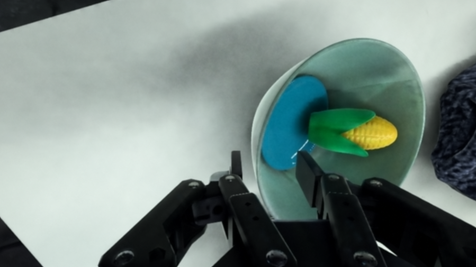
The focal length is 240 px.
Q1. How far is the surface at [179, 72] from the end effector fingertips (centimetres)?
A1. 11.5 cm

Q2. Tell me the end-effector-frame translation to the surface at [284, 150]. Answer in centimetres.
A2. Right: 3.1 cm; down: 2.6 cm; forward: 8.3 cm

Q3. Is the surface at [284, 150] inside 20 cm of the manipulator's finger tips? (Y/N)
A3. Y

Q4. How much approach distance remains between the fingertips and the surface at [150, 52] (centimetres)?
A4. 6.2 cm

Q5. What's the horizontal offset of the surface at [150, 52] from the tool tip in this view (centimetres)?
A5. Left: 9.5 cm

